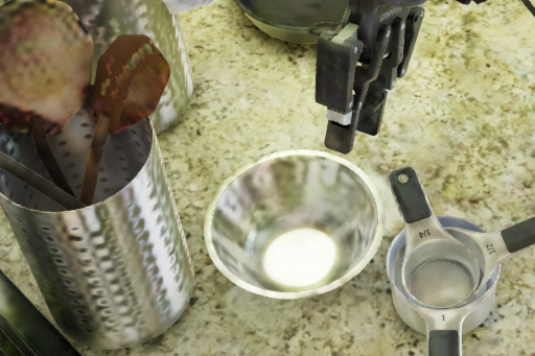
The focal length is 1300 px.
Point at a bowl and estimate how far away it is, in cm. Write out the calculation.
Location: (278, 204)
Edges: (204, 224), (384, 224)
Size in the image = 384 - 204 = 180 px
Actual size ≈ 13.9 cm
Distance from the camera = focal length × actual size / size in the image = 1300 × 13.9 / 180 = 100.4 cm
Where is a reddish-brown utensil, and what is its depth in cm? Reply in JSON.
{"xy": [118, 70], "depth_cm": 90.5}
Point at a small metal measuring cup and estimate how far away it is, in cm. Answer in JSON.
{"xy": [425, 263], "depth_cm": 101.6}
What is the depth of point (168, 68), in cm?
88.2
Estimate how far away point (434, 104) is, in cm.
114.2
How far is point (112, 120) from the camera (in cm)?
91.9
